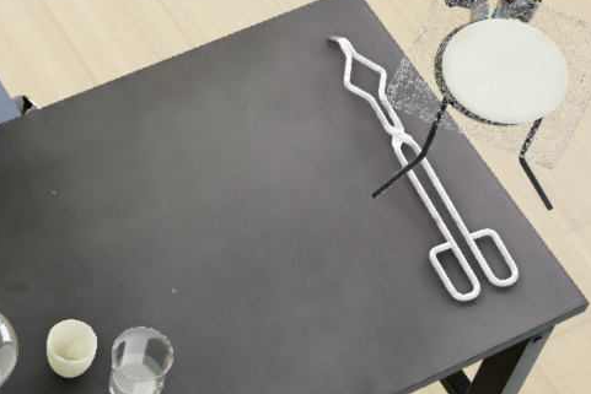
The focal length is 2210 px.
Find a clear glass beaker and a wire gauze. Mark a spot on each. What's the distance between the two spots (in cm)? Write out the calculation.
Clear glass beaker: pixel (136, 389), depth ≈ 187.0 cm
Wire gauze: pixel (530, 79), depth ≈ 178.1 cm
Gap across the image ≈ 40.6 cm
Depth gap = 187.0 − 178.1 = 8.9 cm
Straight-line distance = √(gap across the image² + depth gap²) = √(40.6² + 8.9²) = 41.6 cm
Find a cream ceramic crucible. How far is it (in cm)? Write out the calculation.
Pixel: (71, 355)
Edges: (71, 320), (71, 376)
Apparent size = 376 − 320 = 56 px
True size ≈ 4.8 cm
Distance = focal length × true size / apparent size = 2210 × 4.8 / 56 = 189.4 cm
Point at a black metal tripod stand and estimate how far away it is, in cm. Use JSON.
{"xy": [424, 150], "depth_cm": 184.1}
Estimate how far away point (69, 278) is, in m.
1.964
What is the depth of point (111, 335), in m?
1.939
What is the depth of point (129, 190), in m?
2.020
